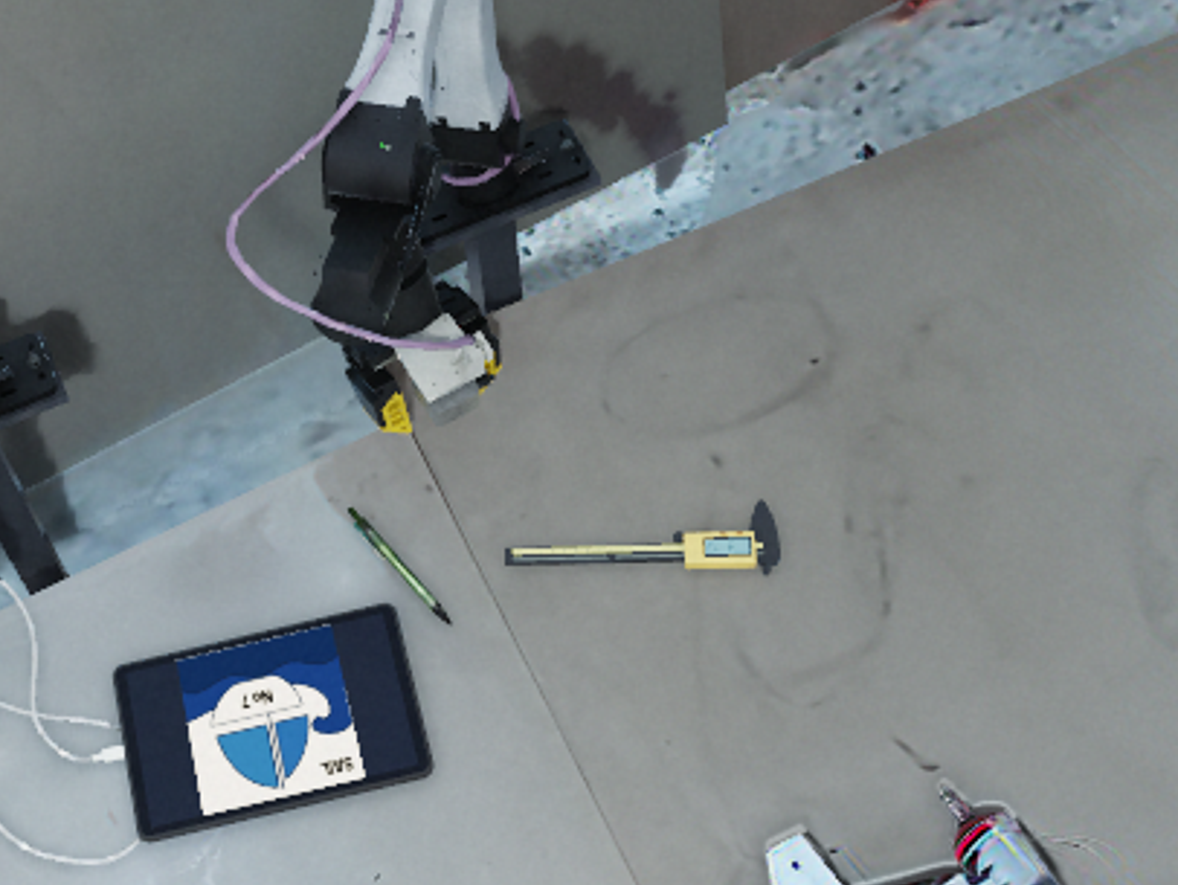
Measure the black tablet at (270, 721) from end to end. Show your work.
True size ≈ 24.9 cm
Edges: (124, 756), (414, 688)
Size in pixels = √((414 - 124)² + (756 - 688)²) = 298 px
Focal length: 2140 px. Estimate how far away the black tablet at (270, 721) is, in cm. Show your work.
Distance from the camera = focal length · true size / size in pixels = 2140 · 24.9 / 298 = 178.8 cm
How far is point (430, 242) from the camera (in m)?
2.039
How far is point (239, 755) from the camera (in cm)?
178.5
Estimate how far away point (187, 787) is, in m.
1.775
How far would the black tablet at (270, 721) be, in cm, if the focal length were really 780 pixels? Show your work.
Distance from the camera = focal length · true size / size in pixels = 780 · 24.9 / 298 = 65.2 cm
